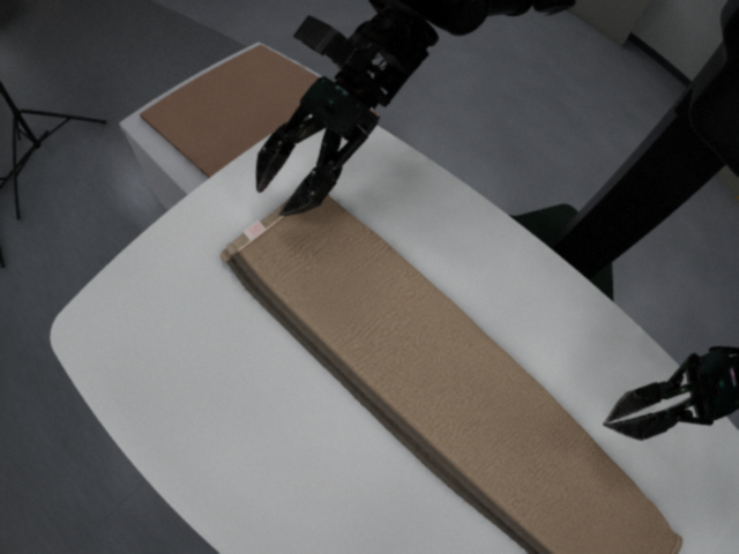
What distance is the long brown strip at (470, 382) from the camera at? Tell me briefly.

Roughly 42.8 cm.

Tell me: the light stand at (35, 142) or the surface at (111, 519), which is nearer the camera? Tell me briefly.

The surface at (111, 519) is nearer.

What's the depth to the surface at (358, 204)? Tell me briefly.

Roughly 52.9 cm.

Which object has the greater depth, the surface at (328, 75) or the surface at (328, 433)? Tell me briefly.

Farther: the surface at (328, 75)

